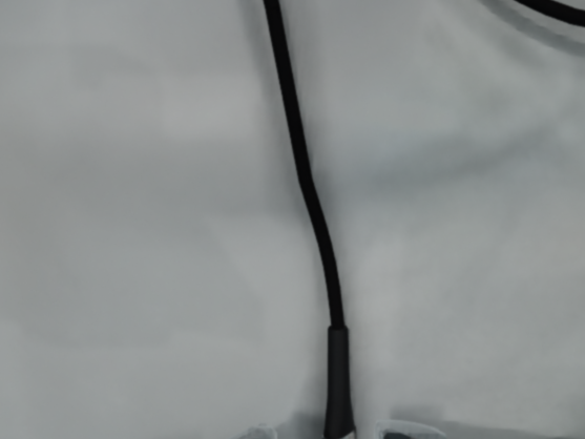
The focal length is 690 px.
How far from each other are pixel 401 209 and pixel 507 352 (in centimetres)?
4.1

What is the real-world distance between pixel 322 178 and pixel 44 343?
0.074 meters

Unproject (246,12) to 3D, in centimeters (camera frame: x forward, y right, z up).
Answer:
(14.2, -0.9, 4.3)

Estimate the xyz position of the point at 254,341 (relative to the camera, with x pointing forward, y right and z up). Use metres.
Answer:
(0.157, -0.009, -0.028)

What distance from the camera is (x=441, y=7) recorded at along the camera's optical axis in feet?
0.462

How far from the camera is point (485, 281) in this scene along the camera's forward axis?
153 mm

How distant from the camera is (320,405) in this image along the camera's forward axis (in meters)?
0.160

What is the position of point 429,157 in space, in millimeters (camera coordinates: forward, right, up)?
(147, 29, 13)

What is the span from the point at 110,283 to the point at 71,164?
0.028 metres

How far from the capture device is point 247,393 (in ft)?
0.526

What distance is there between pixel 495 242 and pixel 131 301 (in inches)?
3.23

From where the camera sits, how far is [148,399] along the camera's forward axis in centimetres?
16.1

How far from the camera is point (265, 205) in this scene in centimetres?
15.1

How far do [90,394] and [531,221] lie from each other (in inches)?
4.23

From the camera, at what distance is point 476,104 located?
0.145 meters

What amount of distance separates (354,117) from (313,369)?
0.058m

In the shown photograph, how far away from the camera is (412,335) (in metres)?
0.156

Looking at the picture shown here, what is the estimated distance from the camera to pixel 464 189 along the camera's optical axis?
0.487 feet
